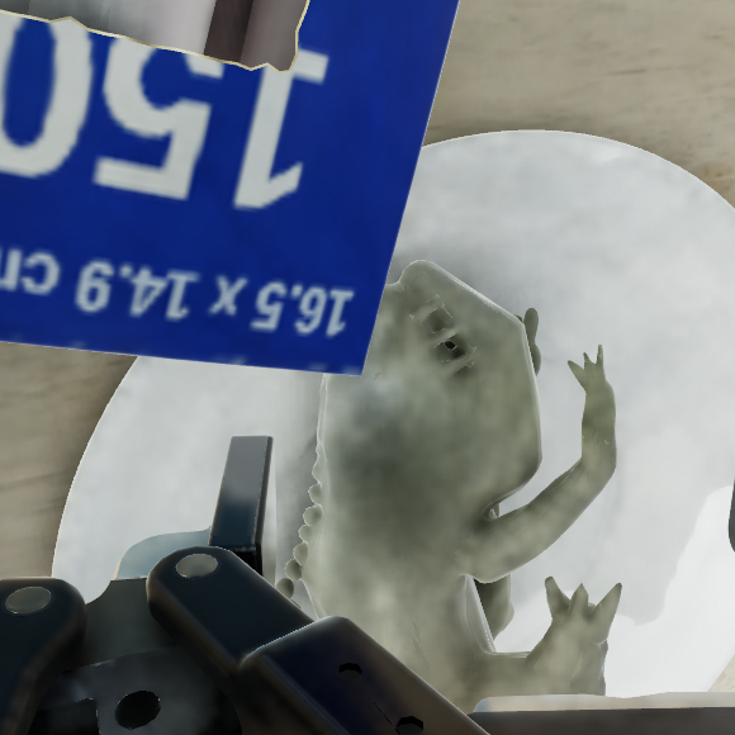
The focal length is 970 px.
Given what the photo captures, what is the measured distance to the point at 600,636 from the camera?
7.02 inches

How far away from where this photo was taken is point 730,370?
0.23 metres

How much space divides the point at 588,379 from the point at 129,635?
95 millimetres

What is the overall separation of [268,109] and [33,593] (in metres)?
0.06

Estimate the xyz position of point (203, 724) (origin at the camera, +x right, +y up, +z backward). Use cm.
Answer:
(-1.9, -4.2, -11.4)

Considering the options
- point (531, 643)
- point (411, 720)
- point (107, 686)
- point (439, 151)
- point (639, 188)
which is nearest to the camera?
point (411, 720)

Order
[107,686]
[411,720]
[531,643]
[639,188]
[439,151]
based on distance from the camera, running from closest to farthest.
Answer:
[411,720] → [107,686] → [439,151] → [639,188] → [531,643]

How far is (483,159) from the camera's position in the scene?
0.576ft

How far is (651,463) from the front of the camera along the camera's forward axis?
0.779 feet

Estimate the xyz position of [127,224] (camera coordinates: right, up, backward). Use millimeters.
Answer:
(-24, 14, -95)

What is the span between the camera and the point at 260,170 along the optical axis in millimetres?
97

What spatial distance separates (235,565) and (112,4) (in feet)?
0.21

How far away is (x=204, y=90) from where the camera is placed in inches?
3.62

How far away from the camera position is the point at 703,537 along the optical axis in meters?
0.25

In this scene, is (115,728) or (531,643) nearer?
(115,728)

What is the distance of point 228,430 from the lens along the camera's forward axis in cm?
18.7

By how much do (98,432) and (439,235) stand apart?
74 millimetres

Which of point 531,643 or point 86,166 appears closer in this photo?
point 86,166

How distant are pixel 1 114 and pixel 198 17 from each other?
0.04m

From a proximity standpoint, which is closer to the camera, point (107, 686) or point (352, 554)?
point (107, 686)

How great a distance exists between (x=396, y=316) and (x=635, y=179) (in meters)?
0.06

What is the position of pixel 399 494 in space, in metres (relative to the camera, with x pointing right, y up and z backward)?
(0.006, -0.023, -0.174)

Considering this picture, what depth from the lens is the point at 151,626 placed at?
0.11m
